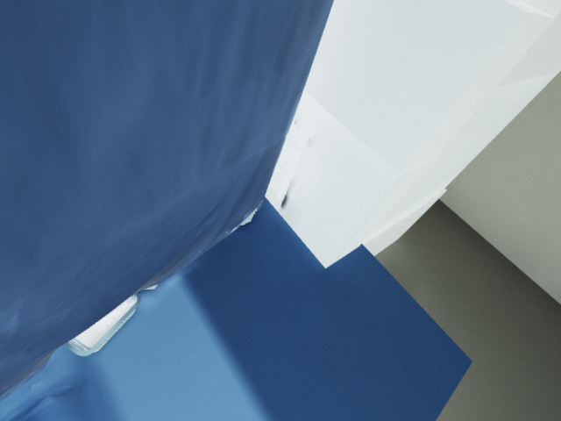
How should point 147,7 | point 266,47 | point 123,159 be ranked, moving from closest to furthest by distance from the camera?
point 147,7
point 123,159
point 266,47

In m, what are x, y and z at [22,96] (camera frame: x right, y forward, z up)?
(-0.323, 0.379, 0.142)

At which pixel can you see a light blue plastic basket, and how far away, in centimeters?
(108,334), 94.2 centimeters

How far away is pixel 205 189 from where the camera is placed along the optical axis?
962mm

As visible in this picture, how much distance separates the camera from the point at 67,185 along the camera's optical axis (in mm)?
522

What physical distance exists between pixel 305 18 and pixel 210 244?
34.79 inches

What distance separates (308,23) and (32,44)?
2.214 ft

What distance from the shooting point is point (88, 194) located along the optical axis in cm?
57.6

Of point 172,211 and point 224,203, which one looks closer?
point 172,211

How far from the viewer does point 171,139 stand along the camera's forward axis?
0.681 m

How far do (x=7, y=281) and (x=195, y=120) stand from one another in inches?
18.85

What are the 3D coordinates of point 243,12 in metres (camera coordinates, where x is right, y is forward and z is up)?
(-0.077, 0.624, 0.408)

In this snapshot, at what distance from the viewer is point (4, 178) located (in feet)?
1.393

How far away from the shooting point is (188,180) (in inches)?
33.39

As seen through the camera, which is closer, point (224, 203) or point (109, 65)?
point (109, 65)

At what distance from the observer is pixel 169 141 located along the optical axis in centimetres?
68.1

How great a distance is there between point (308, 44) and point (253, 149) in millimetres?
367

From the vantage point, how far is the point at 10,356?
0.672 metres
